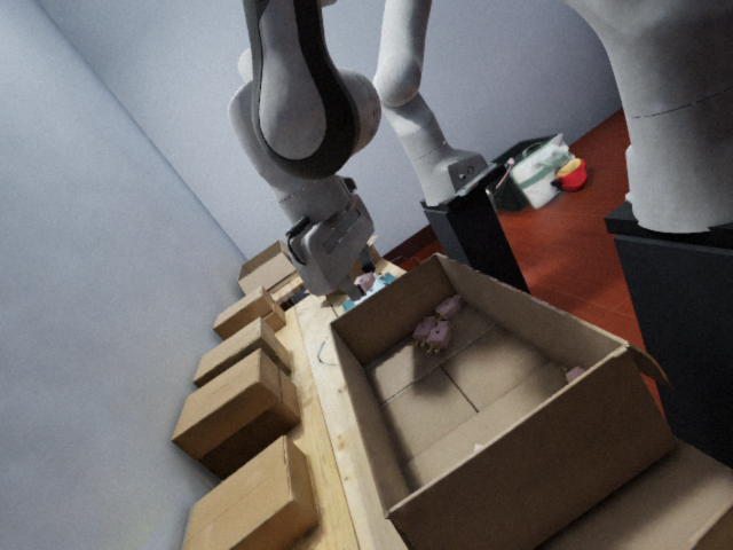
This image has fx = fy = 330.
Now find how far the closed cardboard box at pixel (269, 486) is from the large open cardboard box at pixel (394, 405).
6.7in.
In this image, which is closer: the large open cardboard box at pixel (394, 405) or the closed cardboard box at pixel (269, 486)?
The closed cardboard box.
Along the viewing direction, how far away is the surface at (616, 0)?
12.6in.
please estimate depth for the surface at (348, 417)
18.0in.
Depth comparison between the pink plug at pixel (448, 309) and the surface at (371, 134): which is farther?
The pink plug at pixel (448, 309).
